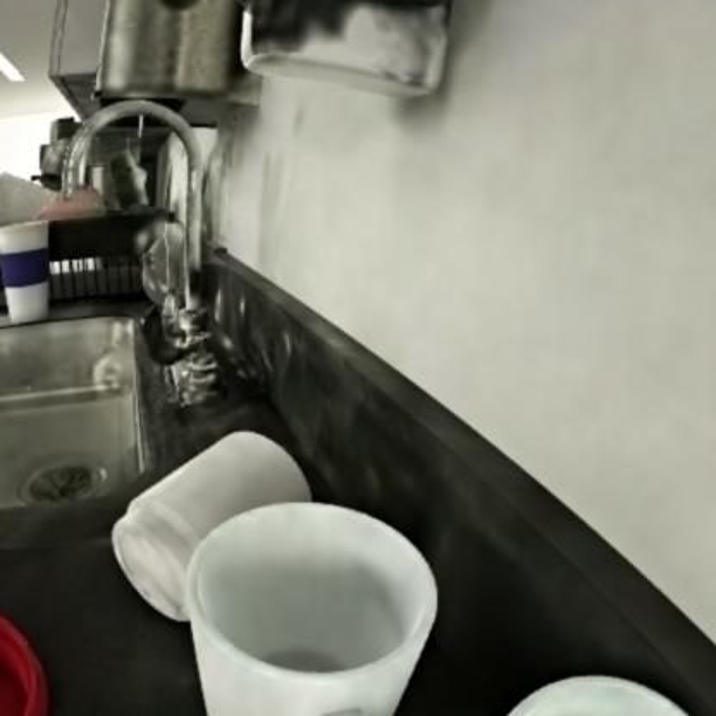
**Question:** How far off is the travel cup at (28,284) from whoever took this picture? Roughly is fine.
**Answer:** The depth is 64 centimeters.

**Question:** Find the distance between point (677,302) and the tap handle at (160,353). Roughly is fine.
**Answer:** Best guess: 35 centimeters.

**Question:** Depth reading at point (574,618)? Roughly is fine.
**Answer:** That's 14 centimeters.

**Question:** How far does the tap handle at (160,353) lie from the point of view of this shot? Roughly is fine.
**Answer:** I'd estimate 37 centimeters.

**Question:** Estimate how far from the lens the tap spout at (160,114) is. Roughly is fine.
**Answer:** The depth is 43 centimeters.

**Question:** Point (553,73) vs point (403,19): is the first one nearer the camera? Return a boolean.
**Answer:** True

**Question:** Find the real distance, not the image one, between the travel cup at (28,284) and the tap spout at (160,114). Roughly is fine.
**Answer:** Around 40 centimeters.

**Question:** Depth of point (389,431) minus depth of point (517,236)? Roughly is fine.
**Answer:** Something like 6 centimeters.

